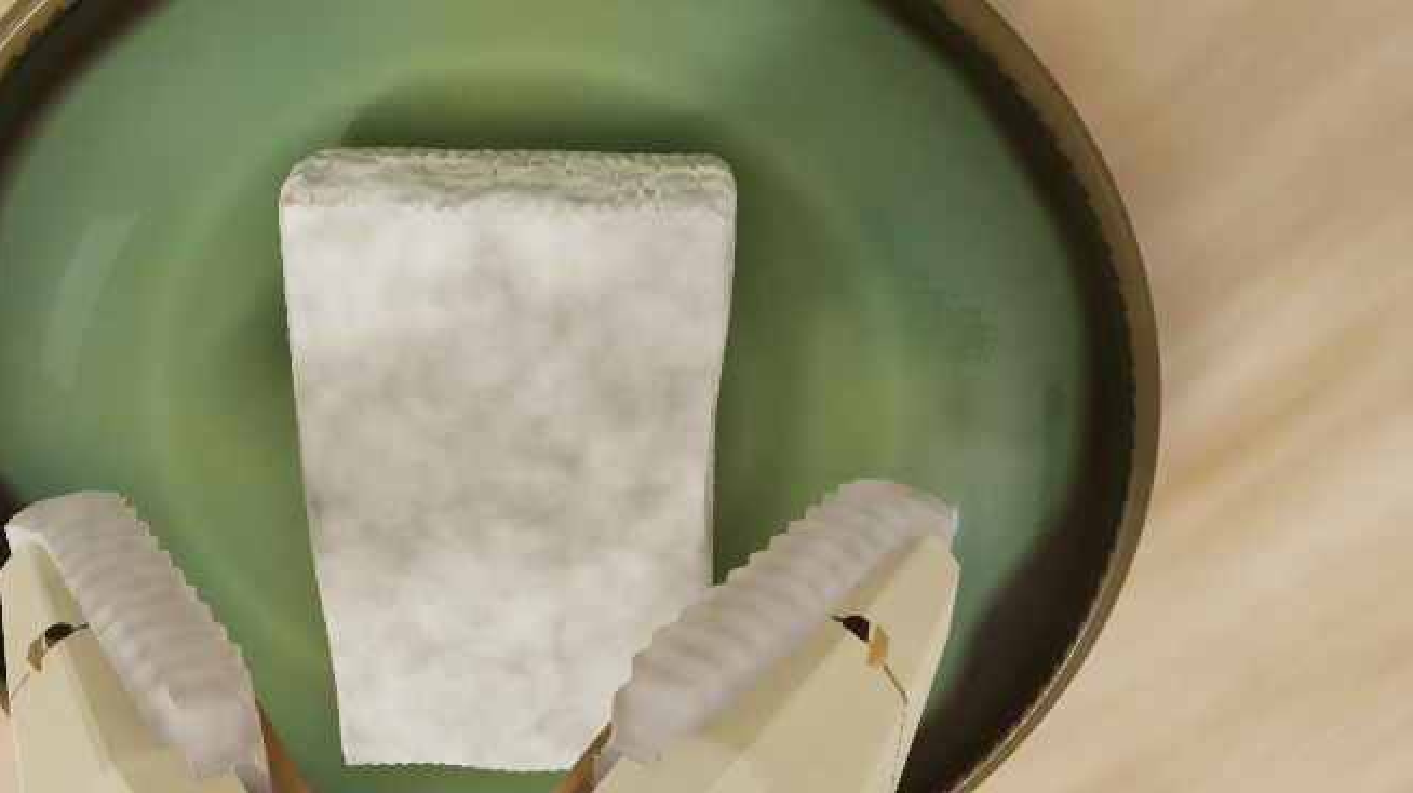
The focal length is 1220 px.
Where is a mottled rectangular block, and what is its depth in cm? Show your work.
Location: (452, 281)
Endpoints: (300, 455), (712, 464)
Apparent size = √((712 − 300)² + (464 − 455)²) = 412 px
Real size ≈ 6.4 cm
Depth = focal length × real size / apparent size = 1220 × 6.4 / 412 = 19.0 cm
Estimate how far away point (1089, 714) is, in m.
0.276
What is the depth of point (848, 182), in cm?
19.6
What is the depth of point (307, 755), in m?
0.249
